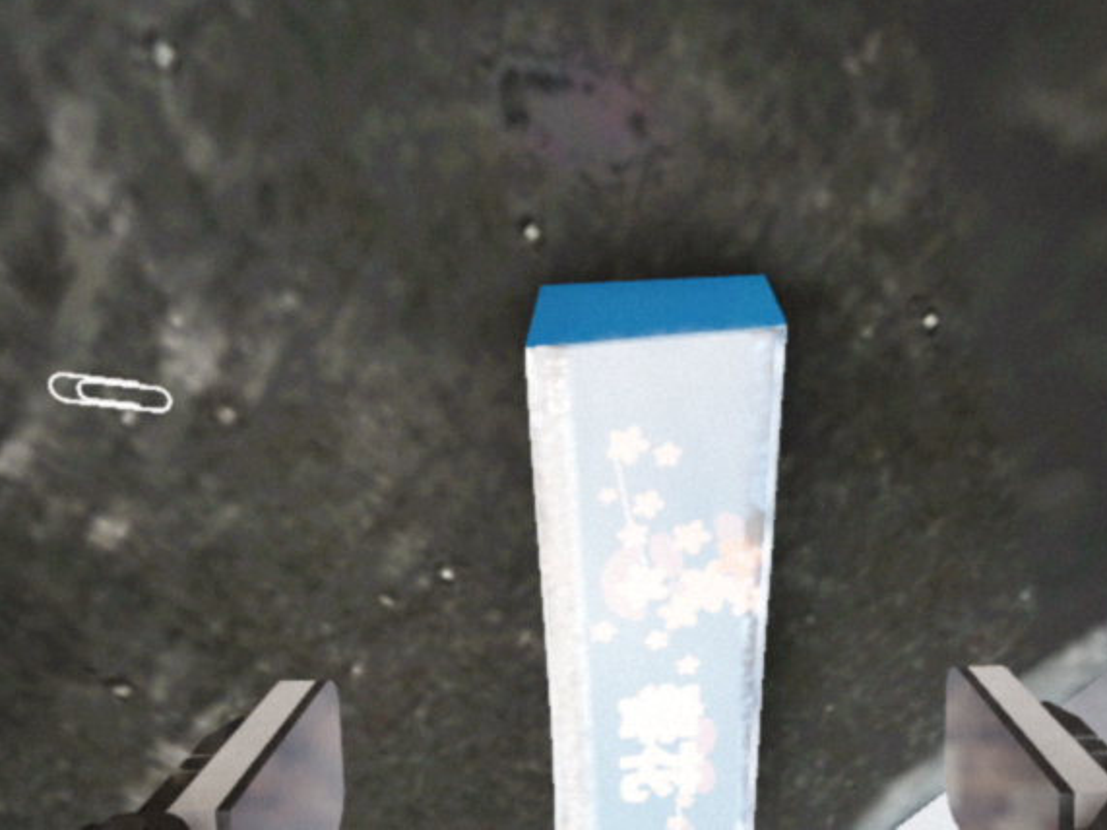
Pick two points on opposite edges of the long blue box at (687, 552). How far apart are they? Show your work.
Real span: about 4.9 cm
Opposite edges: (538, 552), (771, 552)
Span in the image = 771 - 538 = 233 px
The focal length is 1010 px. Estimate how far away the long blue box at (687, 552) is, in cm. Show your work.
Distance from the camera = focal length * real span / span in the image = 1010 * 4.9 / 233 = 21.2 cm
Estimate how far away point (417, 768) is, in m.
0.29
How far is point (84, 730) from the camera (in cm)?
27.8
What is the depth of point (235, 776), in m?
0.11
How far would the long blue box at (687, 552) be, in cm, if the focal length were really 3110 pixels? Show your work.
Distance from the camera = focal length * real span / span in the image = 3110 * 4.9 / 233 = 65.4 cm
